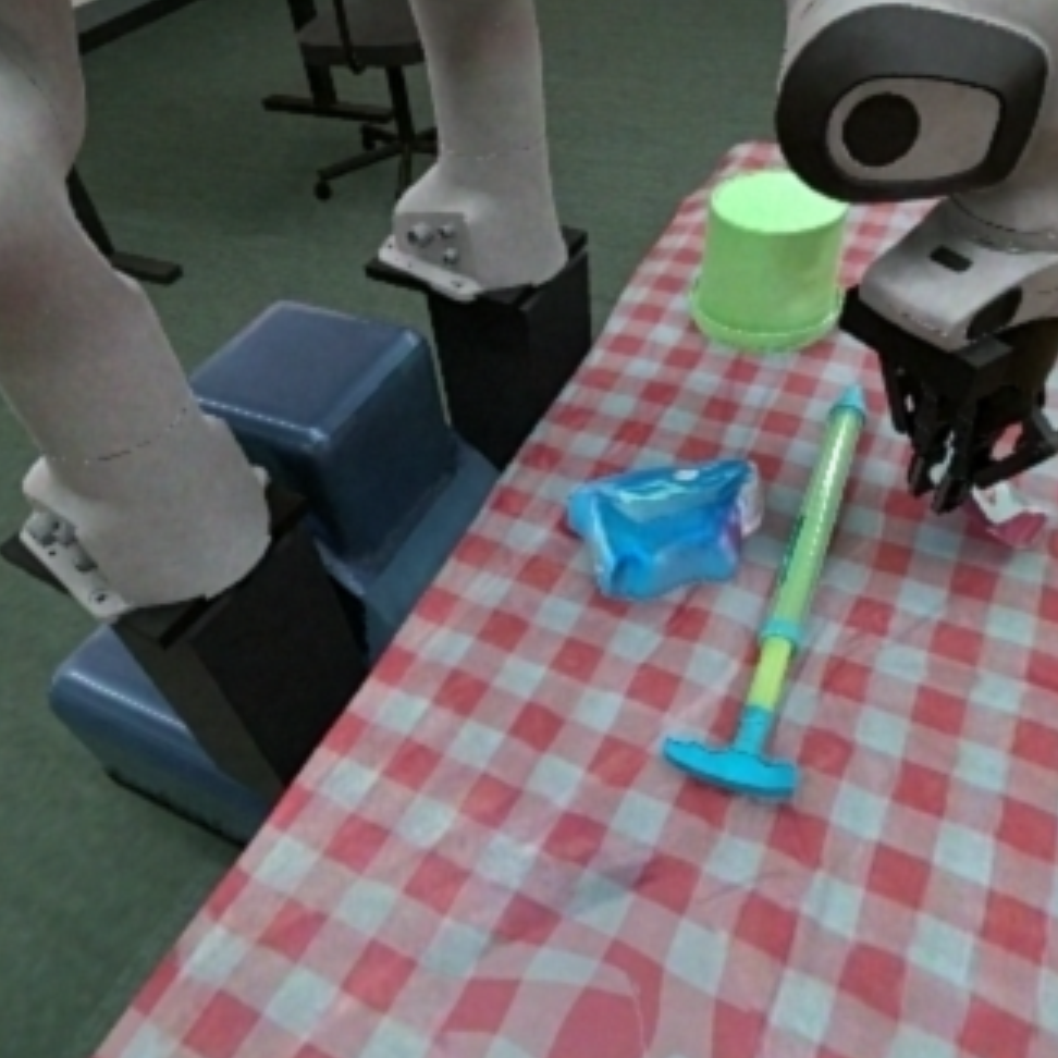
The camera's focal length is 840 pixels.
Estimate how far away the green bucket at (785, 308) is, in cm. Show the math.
Actual size ≈ 17.5 cm
Edge pixels: (761, 352), (774, 169)
Size in the image = √((774 − 761)² + (352 − 169)²) = 183 px
Distance = focal length × actual size / size in the image = 840 × 17.5 / 183 = 80.3 cm
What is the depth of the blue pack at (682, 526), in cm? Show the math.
Actual size ≈ 13.3 cm
Edge pixels: (591, 545), (763, 511)
Size in the image = √((763 − 591)² + (545 − 511)²) = 175 px
Distance = focal length × actual size / size in the image = 840 × 13.3 / 175 = 63.8 cm
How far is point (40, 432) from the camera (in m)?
0.556
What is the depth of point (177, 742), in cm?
100.4
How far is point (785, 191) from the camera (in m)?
0.793
